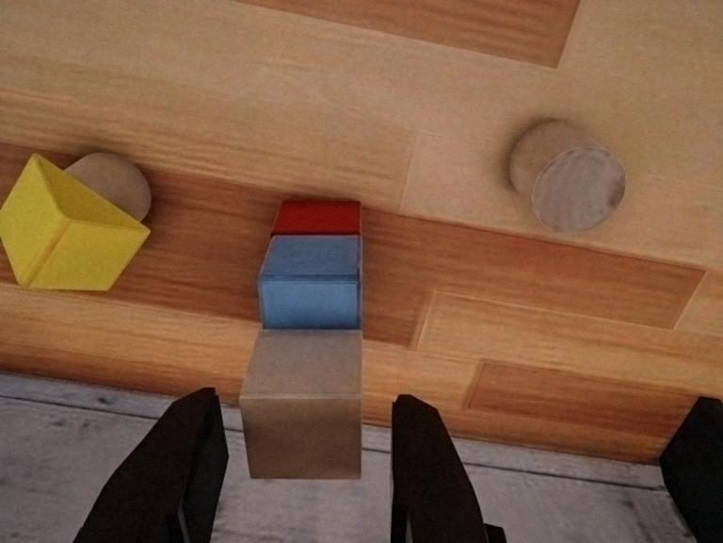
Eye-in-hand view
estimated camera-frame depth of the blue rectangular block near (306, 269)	15.0 cm
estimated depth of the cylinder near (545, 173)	16.1 cm
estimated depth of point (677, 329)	22.5 cm
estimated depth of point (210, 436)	12.4 cm
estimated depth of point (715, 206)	19.9 cm
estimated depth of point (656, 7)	16.6 cm
